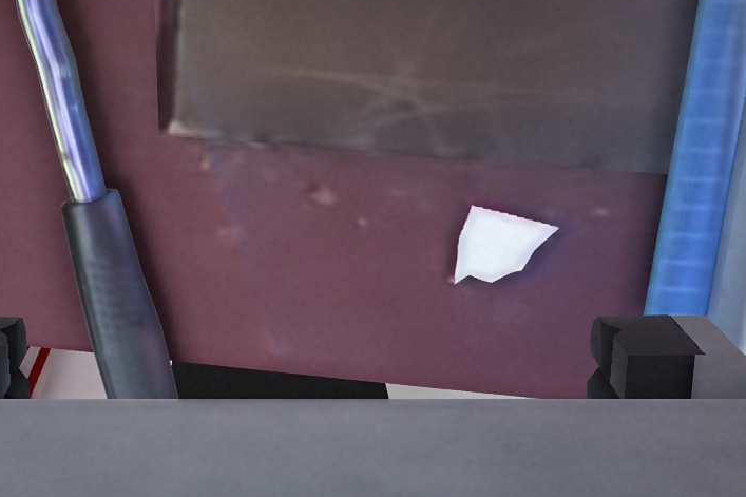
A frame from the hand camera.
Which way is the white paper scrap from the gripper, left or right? Right, no doubt.
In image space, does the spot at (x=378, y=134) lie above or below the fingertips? The spot at (x=378, y=134) appears above the fingertips in the picture.
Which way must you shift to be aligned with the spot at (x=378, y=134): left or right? Right.
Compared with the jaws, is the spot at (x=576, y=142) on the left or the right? The answer is right.
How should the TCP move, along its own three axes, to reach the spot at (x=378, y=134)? The TCP reaches the spot at (x=378, y=134) after a tool-frame translation of 29 mm right, 18 mm down and 240 mm forward.
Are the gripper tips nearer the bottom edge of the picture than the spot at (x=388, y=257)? Yes.
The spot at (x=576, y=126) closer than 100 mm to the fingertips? No.
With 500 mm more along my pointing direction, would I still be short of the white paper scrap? No.
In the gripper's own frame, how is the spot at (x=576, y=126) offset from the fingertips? It's 95 mm right, 15 mm down and 241 mm forward in the gripper's frame.
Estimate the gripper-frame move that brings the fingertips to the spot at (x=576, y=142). In the end effector's own frame, reaching the spot at (x=576, y=142) takes a move of 96 mm right, 21 mm down and 242 mm forward.
